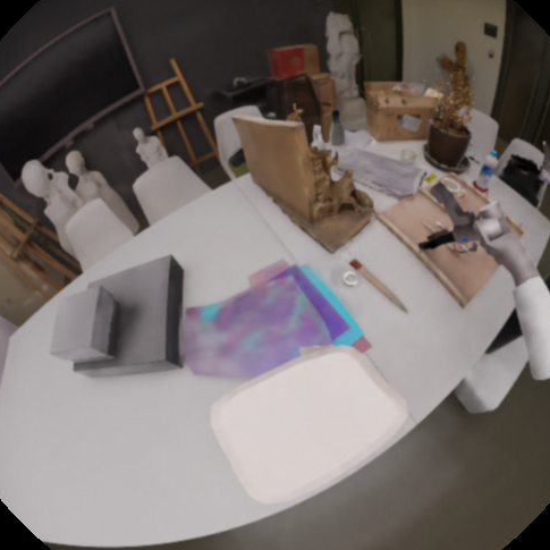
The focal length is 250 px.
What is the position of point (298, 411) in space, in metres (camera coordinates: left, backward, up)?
(-0.033, -0.313, -0.193)

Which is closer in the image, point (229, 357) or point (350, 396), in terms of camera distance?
point (350, 396)

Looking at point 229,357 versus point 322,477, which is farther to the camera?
point 229,357

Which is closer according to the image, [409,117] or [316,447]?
[316,447]

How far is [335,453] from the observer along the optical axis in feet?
0.888

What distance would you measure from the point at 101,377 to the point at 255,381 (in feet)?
2.237

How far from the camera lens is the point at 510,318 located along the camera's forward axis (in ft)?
2.204

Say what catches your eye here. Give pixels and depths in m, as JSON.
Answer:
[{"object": "golden-brown sculpted model", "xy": [344, 204], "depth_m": 0.815}, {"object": "flat grey box", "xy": [151, 352], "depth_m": 0.599}]

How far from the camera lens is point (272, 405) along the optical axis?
0.324 metres

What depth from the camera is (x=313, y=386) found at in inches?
12.98

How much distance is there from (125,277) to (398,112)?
1.467 m

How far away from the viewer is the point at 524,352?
0.789m

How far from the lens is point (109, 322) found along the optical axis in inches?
24.31

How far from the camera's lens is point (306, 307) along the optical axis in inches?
27.30

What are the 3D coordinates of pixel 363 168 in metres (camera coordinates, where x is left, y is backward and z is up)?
(-0.397, -0.991, 0.477)

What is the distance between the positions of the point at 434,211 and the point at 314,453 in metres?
0.922

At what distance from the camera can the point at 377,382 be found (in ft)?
1.040

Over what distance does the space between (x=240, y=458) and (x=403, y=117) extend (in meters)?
1.496
